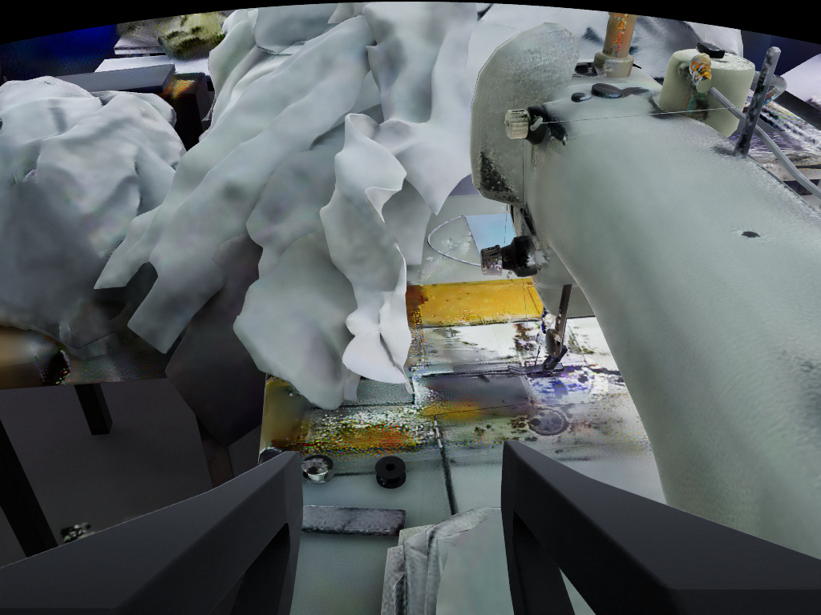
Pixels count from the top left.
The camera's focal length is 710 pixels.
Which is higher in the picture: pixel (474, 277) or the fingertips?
pixel (474, 277)
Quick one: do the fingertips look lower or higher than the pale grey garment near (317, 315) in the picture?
lower
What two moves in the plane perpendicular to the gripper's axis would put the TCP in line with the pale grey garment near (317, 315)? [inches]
left 2.6; down 4.1
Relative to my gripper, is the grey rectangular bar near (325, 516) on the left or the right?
left
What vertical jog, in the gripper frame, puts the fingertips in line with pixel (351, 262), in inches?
down 3.3
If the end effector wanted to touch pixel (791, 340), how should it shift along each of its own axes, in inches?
right 4.1; up 0.1; forward 2.5
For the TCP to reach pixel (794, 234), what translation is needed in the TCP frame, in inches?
right 5.2; up 0.7; forward 4.7
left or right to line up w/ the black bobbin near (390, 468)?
left
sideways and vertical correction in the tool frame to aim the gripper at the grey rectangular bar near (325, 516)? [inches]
left 1.8; down 6.6
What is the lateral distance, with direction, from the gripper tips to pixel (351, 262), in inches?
left 1.8
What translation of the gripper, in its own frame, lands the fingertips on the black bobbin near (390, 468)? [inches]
left 0.4; down 6.3; forward 9.9
